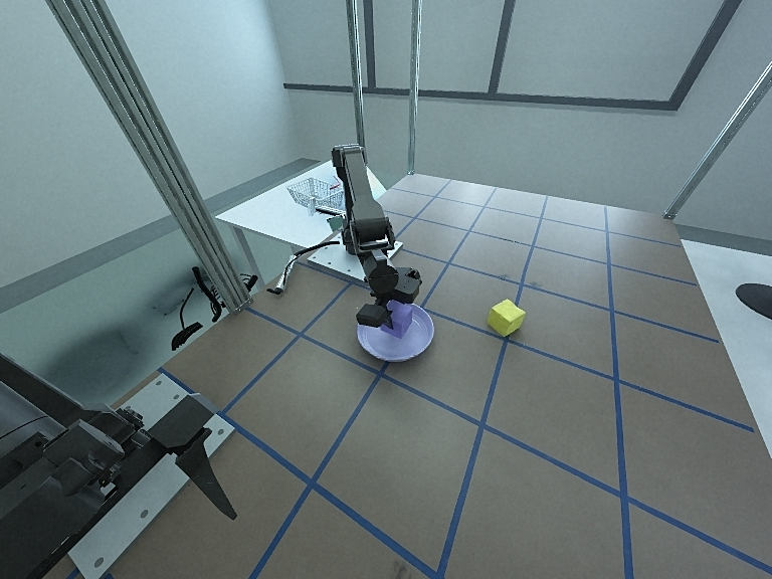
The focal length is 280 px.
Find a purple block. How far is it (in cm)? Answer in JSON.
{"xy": [405, 315], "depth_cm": 65.3}
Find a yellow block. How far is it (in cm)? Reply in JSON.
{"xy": [501, 317], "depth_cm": 69.6}
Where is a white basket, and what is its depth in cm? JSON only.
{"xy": [305, 204], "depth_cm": 146.5}
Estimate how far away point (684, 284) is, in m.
0.847
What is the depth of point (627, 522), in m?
0.442
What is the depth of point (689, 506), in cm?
45.5
